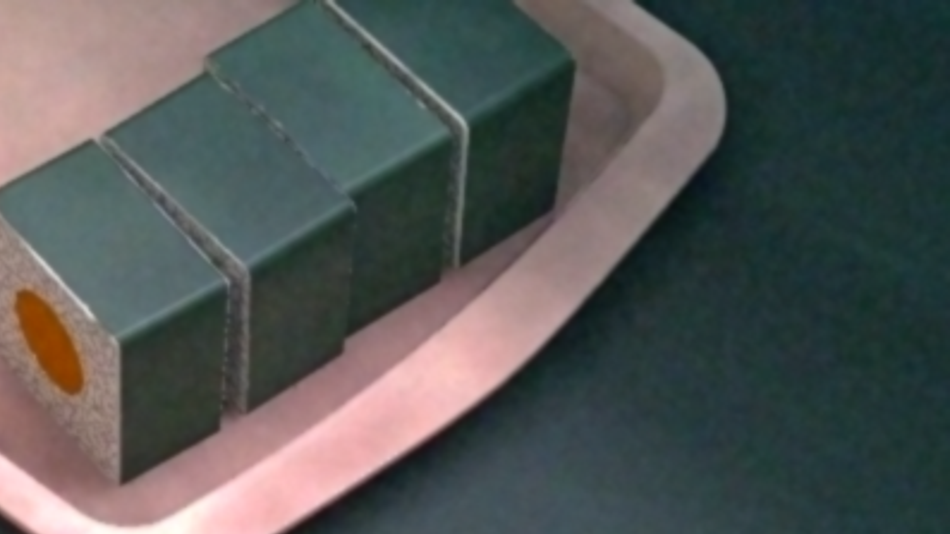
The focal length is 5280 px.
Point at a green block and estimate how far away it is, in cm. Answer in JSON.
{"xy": [369, 144], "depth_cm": 83.1}
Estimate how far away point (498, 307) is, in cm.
84.8
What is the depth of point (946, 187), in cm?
87.6
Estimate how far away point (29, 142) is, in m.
0.880
